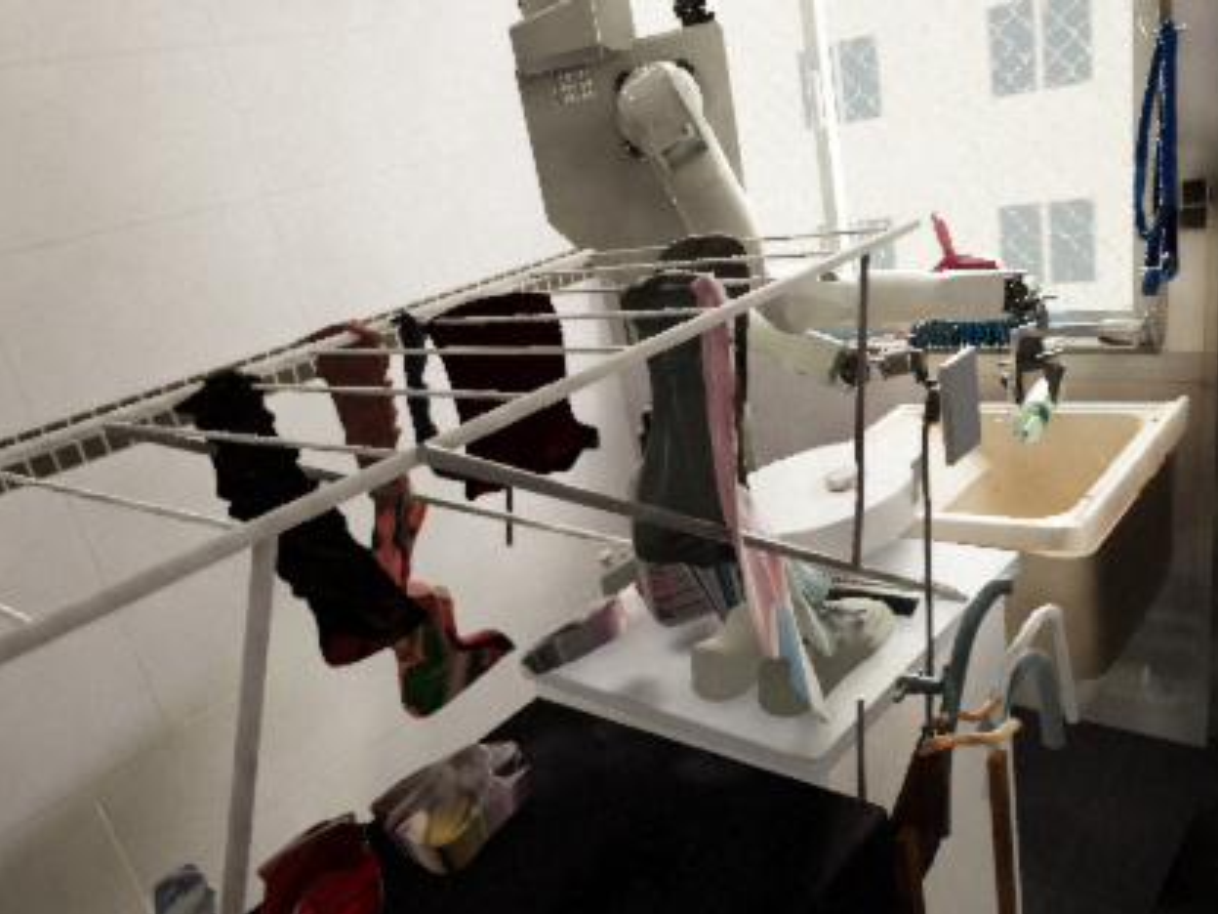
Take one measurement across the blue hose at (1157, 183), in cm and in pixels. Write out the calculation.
Actual size ≈ 44.3 cm
Opposite edges: (1153, 295), (1163, 21)
Apparent size = √((1163 − 1153)² + (295 − 21)²) = 274 px
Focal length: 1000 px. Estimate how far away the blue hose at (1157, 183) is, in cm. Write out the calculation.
Distance = focal length × actual size ÷ apparent size = 1000 × 44.3 ÷ 274 = 161.7 cm
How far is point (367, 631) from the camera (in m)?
1.209
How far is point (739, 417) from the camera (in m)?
1.344
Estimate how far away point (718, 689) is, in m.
1.331
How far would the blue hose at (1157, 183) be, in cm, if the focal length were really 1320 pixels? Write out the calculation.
Distance = focal length × actual size ÷ apparent size = 1320 × 44.3 ÷ 274 = 213.4 cm
